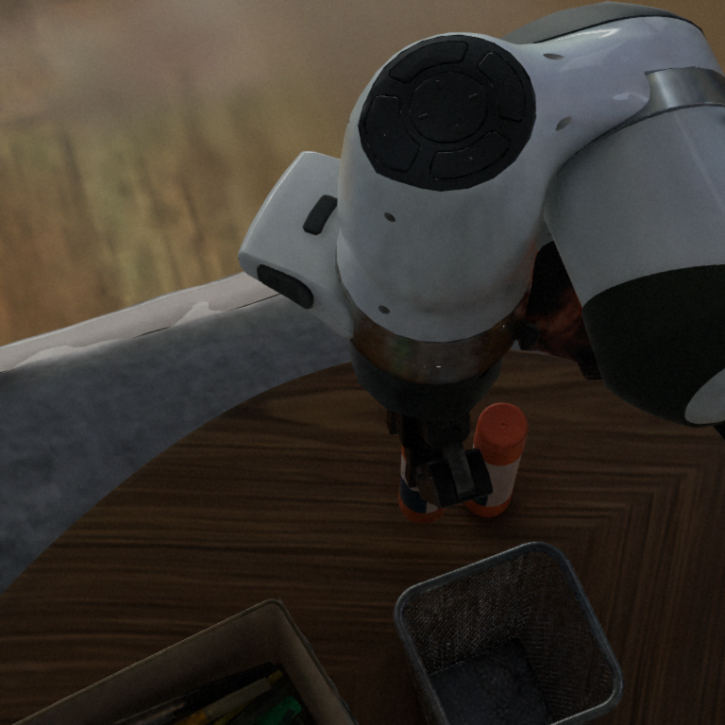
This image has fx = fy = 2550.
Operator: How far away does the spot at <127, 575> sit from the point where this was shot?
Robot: 1.4 m
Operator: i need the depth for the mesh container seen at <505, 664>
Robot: 1.4 m
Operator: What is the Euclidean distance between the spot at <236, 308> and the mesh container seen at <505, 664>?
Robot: 0.7 m
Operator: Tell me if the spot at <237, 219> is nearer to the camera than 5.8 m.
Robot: yes
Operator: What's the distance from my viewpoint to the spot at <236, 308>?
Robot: 2.1 m
